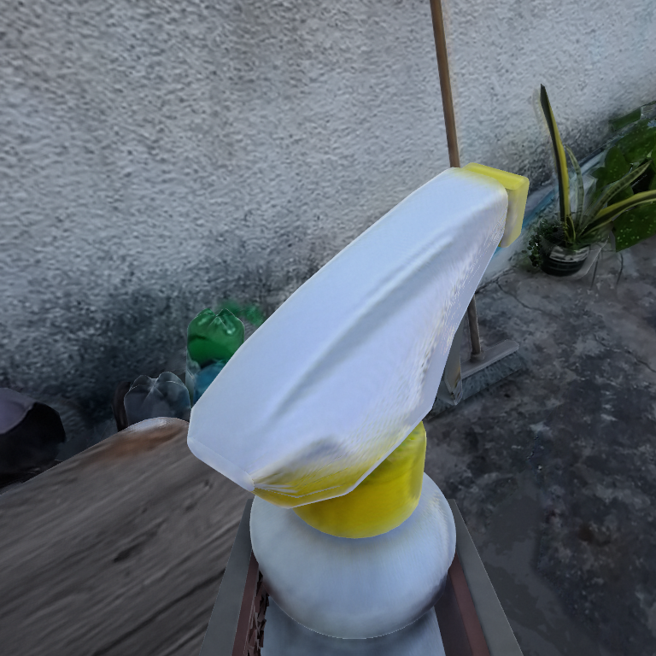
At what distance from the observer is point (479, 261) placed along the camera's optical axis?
106 millimetres

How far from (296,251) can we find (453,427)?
0.51 meters

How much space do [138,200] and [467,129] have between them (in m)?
0.84

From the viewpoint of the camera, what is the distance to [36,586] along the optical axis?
0.35 m

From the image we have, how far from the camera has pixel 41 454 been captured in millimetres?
898

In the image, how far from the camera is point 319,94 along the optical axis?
1087 mm

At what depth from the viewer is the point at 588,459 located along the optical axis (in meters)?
1.26

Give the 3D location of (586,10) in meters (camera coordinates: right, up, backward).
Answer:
(0.657, 0.807, -1.533)

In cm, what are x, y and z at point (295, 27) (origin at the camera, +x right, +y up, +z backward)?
(-5.3, 49.4, -99.2)

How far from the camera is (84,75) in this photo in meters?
0.81

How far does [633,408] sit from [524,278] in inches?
19.99

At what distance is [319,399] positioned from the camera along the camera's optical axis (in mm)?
82

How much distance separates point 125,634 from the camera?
33.1cm

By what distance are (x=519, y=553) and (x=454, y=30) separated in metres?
1.04

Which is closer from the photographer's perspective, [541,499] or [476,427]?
[541,499]

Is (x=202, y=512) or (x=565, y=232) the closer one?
(x=202, y=512)

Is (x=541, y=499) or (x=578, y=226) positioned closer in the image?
(x=541, y=499)
